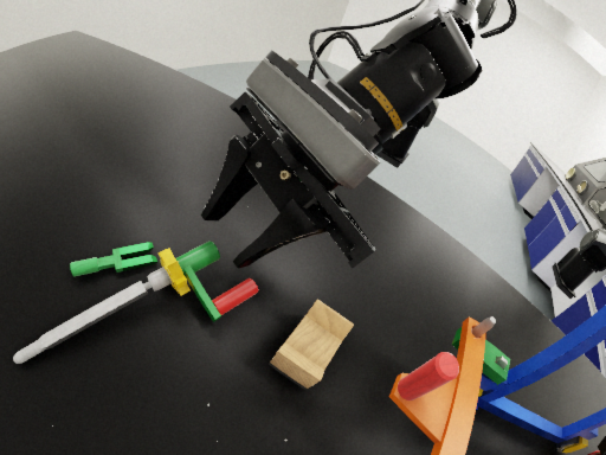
Measured from the camera, the closer of the cradle at (318, 340) and the surface at (173, 199) is the cradle at (318, 340).
From the look of it, the crank shaft at (181, 271) is 20cm from the camera.
Comparing how far the green two-pronged fork at (95, 263) and the surface at (425, 333) are from the camera, the nearer is the green two-pronged fork at (95, 263).
The distance from the cradle at (318, 340) to the green two-pronged fork at (95, 263) is 20cm.
The crank shaft at (181, 271) lies at a distance from the surface at (425, 333) of about 25cm.
Of the two, the surface at (451, 78) and the surface at (429, 366), the farther is the surface at (451, 78).
